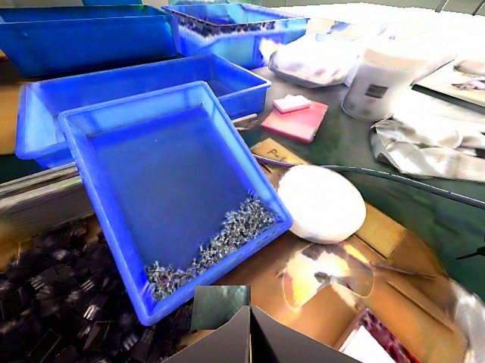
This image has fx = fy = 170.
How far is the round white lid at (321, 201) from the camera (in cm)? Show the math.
Real size: about 10.8 cm
Opposite edges: (309, 164), (336, 242)
Size in the image = sqrt((336 - 309)^2 + (242 - 164)^2) = 83 px
Depth = focal length * real size / size in the image = 170 * 10.8 / 83 = 22.1 cm
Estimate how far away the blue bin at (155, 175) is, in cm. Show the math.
Real size: about 21.5 cm
Opposite edges: (144, 93), (219, 278)
Size in the image = sqrt((219 - 144)^2 + (278 - 93)^2) = 200 px
Depth = focal length * real size / size in the image = 170 * 21.5 / 200 = 18.3 cm
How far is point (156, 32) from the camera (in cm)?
55.6
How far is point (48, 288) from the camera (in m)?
0.149
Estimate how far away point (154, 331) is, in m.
0.142
